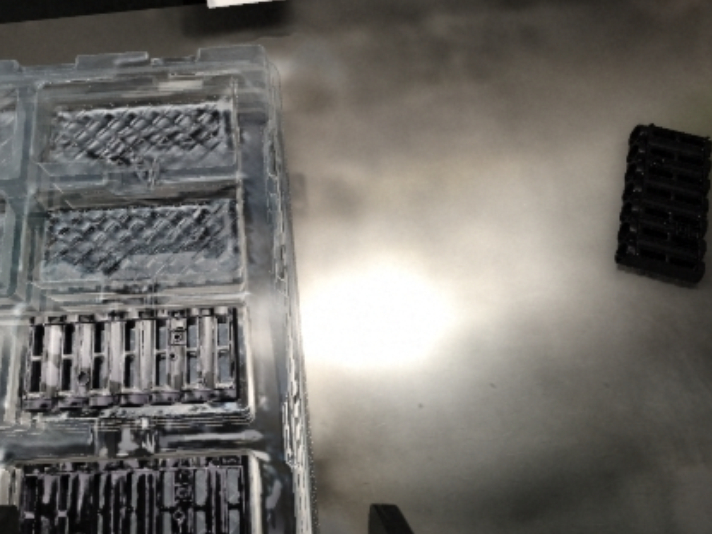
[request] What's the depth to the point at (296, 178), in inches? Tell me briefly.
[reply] The camera is separated from the point at (296, 178) by 22.8 in.
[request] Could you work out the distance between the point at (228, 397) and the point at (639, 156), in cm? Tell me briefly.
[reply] Taking depth into account, the point at (228, 397) and the point at (639, 156) are 45.9 cm apart.
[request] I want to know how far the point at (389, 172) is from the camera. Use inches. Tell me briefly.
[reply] The distance between the lens and the point at (389, 172) is 23.5 in.
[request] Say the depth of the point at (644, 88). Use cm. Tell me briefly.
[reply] From where the picture was taken, the point at (644, 88) is about 67.1 cm away.
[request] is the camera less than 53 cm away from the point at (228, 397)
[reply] yes
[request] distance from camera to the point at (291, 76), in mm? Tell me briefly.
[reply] From the lens, the point at (291, 76) is about 621 mm away.
